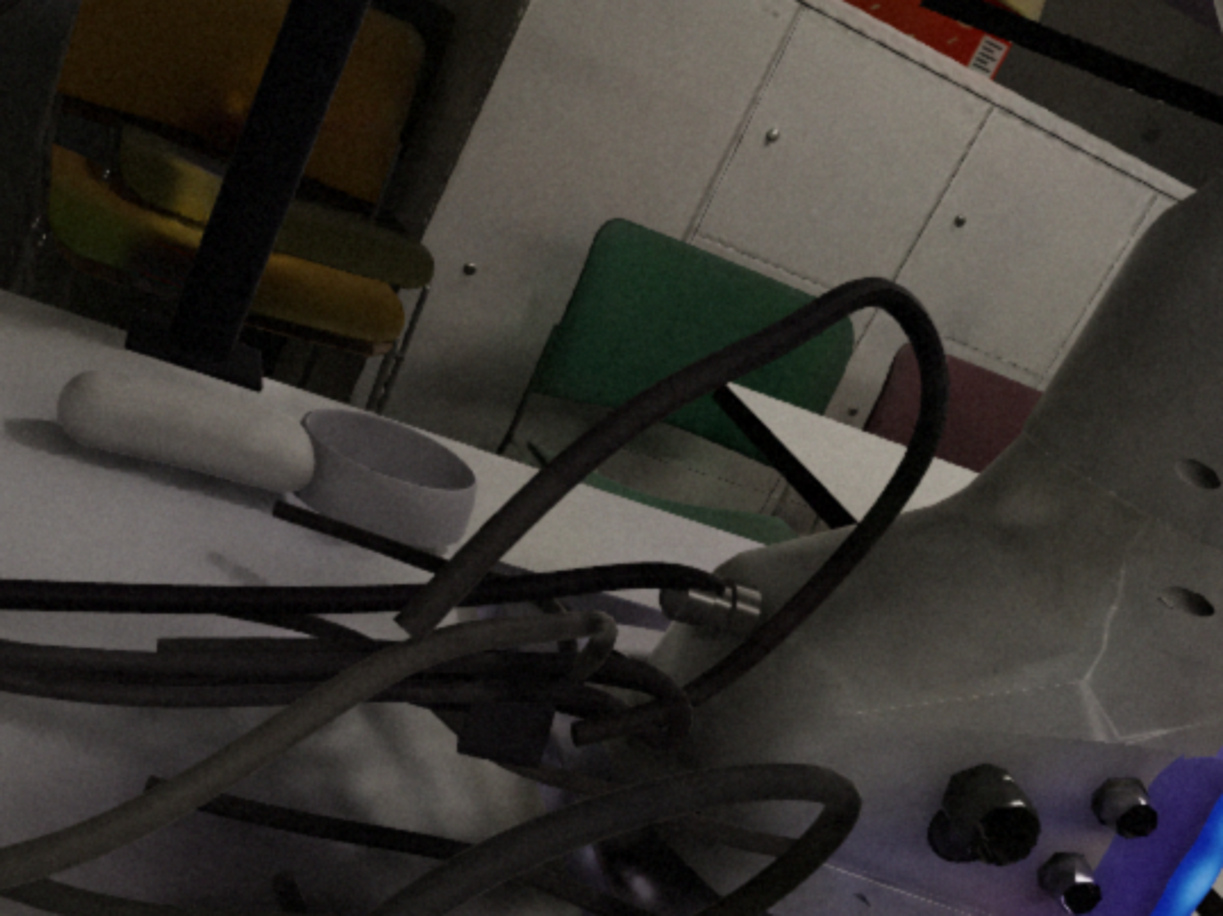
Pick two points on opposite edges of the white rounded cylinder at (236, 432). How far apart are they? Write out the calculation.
True span ≈ 17.2 cm
Endpoints: (70, 381), (474, 505)
Apparent span = √((474 − 70)² + (505 − 381)²) = 423 px
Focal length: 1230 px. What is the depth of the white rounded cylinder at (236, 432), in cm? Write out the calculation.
Depth = focal length × true span ÷ apparent span = 1230 × 17.2 ÷ 423 = 50.0 cm
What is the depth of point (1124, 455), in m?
0.37
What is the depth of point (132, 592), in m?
0.34
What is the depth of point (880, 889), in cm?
37.3
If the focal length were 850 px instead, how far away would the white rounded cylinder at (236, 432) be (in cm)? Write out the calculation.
Depth = focal length × true span ÷ apparent span = 850 × 17.2 ÷ 423 = 34.6 cm
